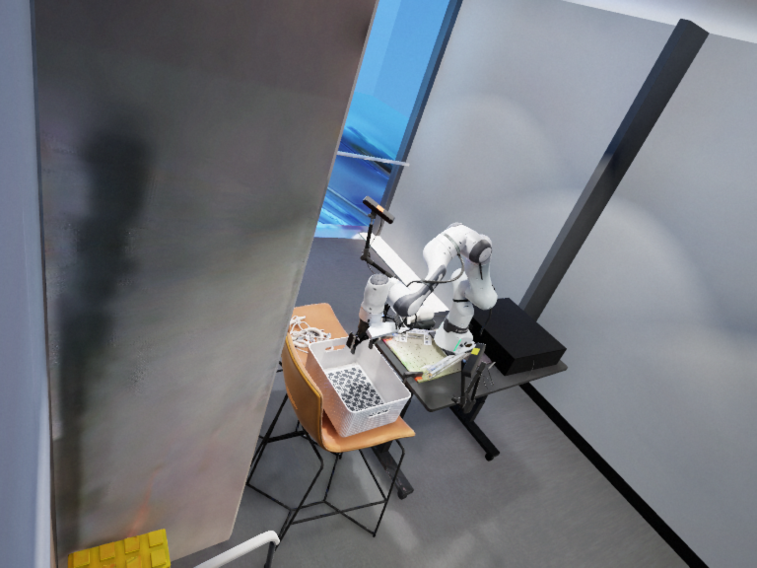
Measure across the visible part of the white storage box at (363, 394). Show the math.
True size ≈ 40.7 cm
Edge pixels: (338, 338), (378, 426)
Size in pixels = sqrt((378 - 338)^2 + (426 - 338)^2) = 97 px
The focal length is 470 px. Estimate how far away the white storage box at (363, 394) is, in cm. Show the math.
Distance from the camera = focal length * true size / size in pixels = 470 * 40.7 / 97 = 197.2 cm
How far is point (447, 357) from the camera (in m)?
2.253
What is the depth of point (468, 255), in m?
1.887
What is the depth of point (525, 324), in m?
2.630
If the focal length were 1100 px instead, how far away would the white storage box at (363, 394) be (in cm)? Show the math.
Distance from the camera = focal length * true size / size in pixels = 1100 * 40.7 / 97 = 461.5 cm
